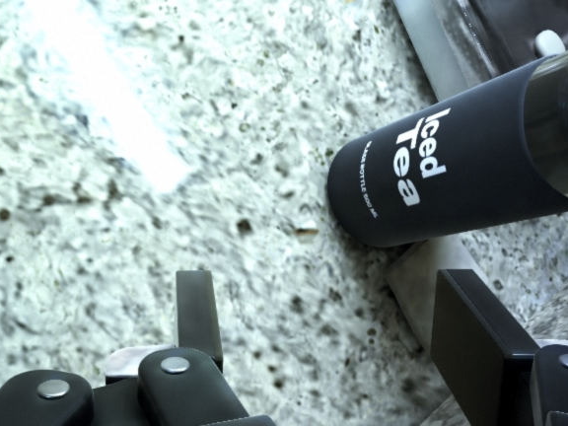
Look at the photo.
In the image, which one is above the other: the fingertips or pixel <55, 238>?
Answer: pixel <55, 238>
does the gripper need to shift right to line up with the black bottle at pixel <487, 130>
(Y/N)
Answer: Y
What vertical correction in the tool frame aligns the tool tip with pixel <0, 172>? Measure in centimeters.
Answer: down: 4.5
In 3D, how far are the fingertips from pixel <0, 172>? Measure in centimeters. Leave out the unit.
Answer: 28.6
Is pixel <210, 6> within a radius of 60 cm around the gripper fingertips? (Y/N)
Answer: Y
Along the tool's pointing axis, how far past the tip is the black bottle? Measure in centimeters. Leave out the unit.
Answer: 18.6
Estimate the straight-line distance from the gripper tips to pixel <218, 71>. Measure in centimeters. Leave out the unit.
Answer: 32.1
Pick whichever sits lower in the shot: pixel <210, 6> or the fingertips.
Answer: the fingertips
